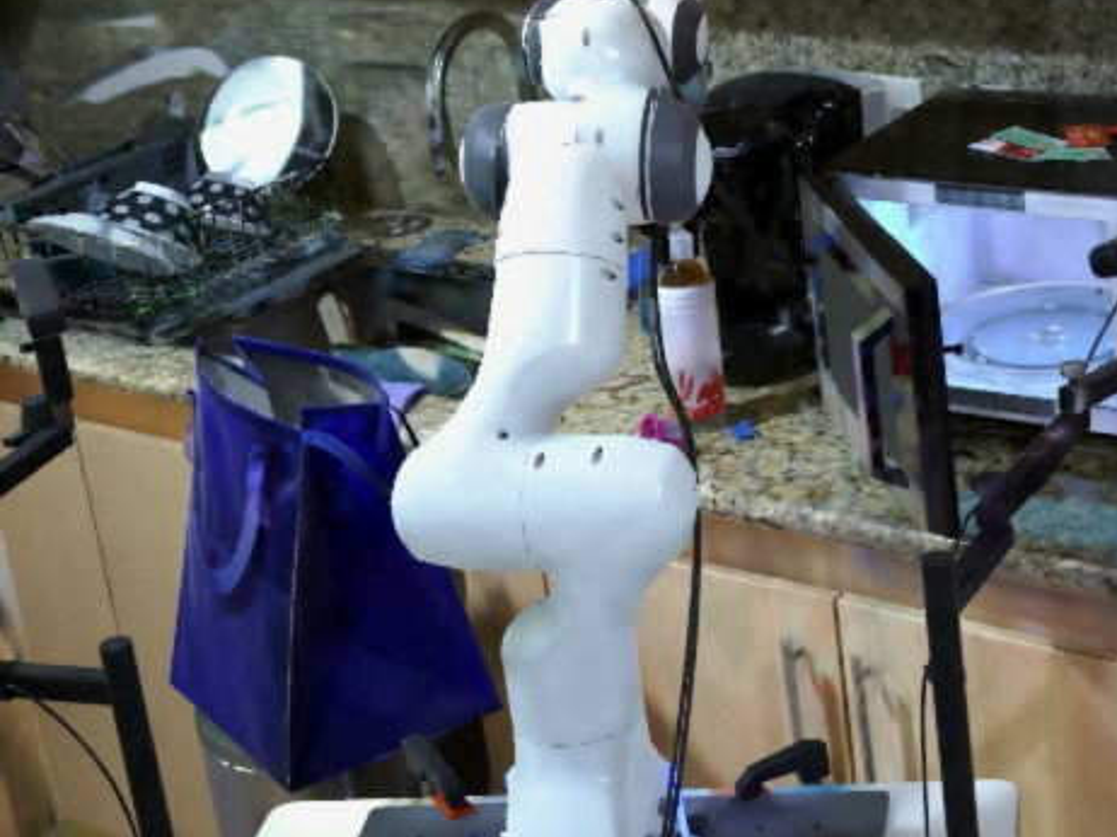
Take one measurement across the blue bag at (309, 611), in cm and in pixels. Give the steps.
Physical span ≈ 45.2 cm
Edges: (231, 360), (358, 766)
Span in pixels = √((358 - 231)² + (766 - 360)²) = 425 px
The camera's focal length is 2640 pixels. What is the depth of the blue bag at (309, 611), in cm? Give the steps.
Depth = focal length × physical span / span in pixels = 2640 × 45.2 / 425 = 280.8 cm
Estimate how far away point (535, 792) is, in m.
2.160
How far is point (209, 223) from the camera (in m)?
3.609
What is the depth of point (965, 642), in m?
2.650
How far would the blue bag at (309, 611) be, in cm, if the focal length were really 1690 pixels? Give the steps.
Depth = focal length × physical span / span in pixels = 1690 × 45.2 / 425 = 179.7 cm
